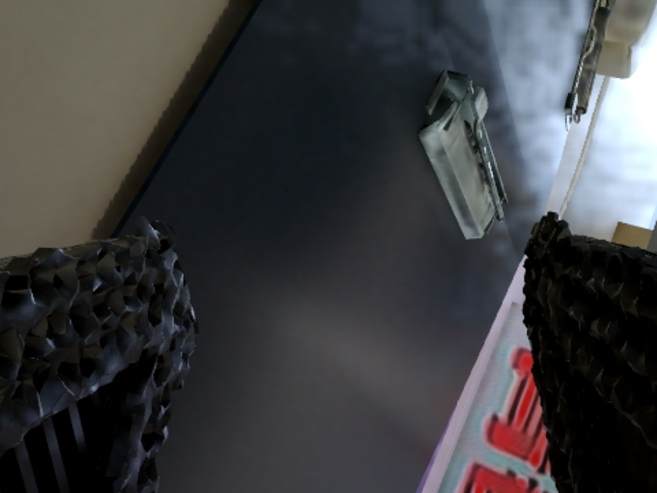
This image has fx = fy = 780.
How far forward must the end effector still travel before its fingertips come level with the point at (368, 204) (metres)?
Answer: Close to 0.16 metres.
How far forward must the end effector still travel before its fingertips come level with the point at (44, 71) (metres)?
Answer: Close to 0.06 metres.
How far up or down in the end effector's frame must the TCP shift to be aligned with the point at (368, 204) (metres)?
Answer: You'd move 0.06 metres down.
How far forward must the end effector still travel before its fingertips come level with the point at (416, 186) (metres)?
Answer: Close to 0.19 metres.
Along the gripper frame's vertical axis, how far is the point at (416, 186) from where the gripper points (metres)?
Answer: Move 0.07 metres down.
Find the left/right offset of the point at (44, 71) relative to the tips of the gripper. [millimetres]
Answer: Just about 66 millimetres left.
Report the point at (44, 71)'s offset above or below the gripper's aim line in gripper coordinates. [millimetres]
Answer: You'd move 12 millimetres up.
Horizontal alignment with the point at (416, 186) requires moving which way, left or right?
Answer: Right!
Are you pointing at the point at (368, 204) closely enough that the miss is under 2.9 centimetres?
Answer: no
